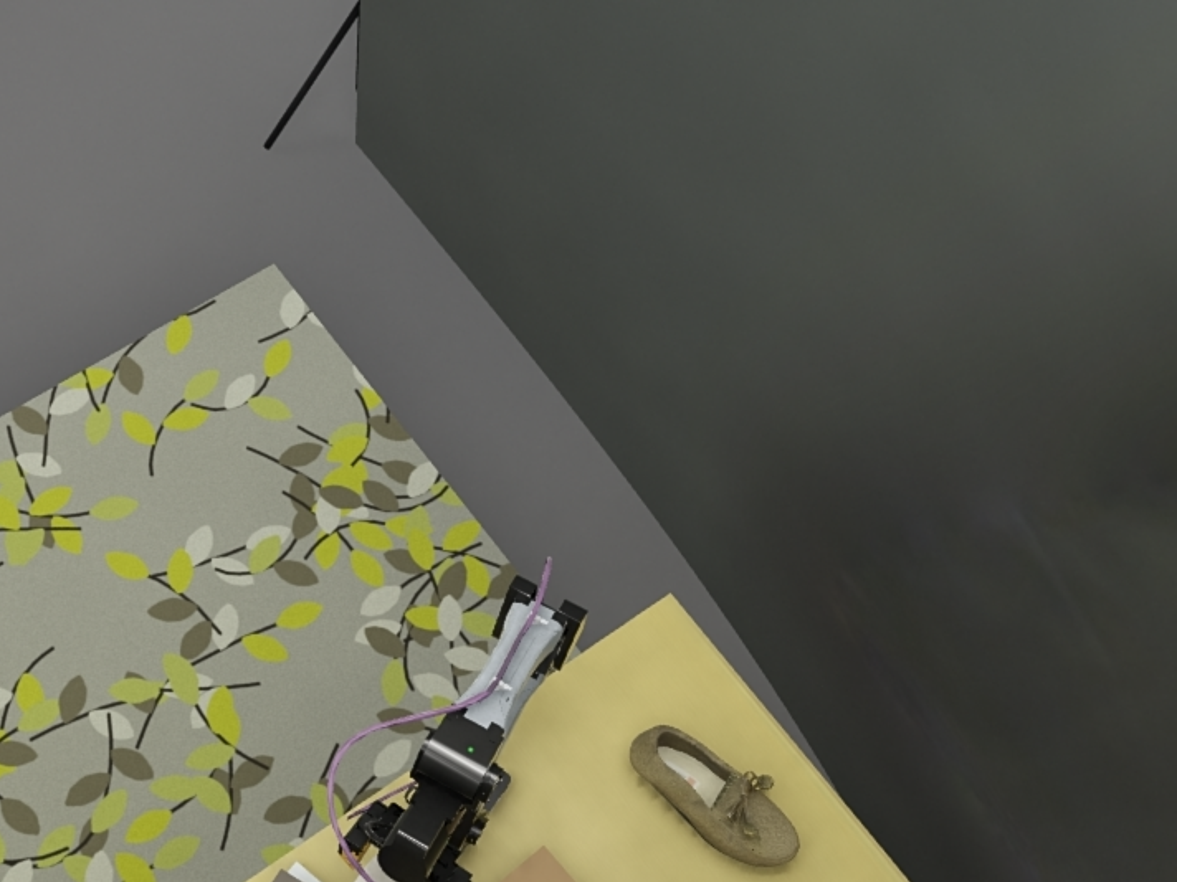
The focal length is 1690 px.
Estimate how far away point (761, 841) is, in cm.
213.0
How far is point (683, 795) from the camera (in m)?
2.135
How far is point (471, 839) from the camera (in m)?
2.032
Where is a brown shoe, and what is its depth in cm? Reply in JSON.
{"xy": [723, 787], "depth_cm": 213.8}
